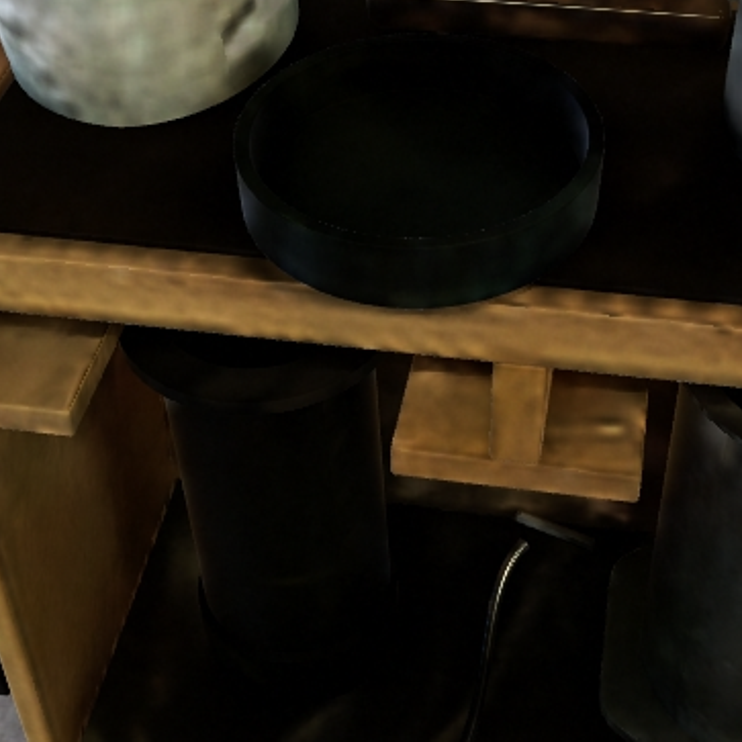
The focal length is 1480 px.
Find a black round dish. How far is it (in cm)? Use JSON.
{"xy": [360, 148], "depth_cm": 29.3}
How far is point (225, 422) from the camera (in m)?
0.344
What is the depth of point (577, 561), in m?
0.452
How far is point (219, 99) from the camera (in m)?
0.306
